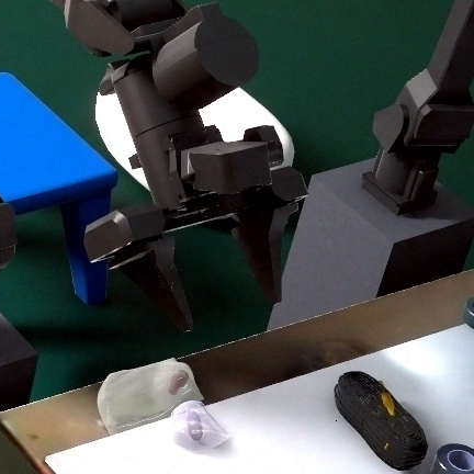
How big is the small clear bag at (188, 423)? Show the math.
True size ≈ 5.3 cm
Opposite edges: (175, 408), (211, 448)
Size in pixels = √((211 − 175)² + (448 − 408)²) = 54 px
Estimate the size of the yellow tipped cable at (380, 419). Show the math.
True size ≈ 11.7 cm
Opposite edges: (341, 375), (420, 464)
Size in pixels = √((420 − 341)² + (464 − 375)²) = 119 px
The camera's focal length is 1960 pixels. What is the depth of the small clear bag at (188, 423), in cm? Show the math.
Depth = focal length × true size / size in pixels = 1960 × 5.3 / 54 = 192.4 cm
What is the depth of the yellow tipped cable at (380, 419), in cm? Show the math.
Depth = focal length × true size / size in pixels = 1960 × 11.7 / 119 = 192.7 cm
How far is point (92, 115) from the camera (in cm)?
292.0
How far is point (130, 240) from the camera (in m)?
1.451
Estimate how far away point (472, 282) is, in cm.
212.5
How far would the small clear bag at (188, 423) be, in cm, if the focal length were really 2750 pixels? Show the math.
Depth = focal length × true size / size in pixels = 2750 × 5.3 / 54 = 269.9 cm
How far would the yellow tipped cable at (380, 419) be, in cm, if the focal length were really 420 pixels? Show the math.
Depth = focal length × true size / size in pixels = 420 × 11.7 / 119 = 41.3 cm
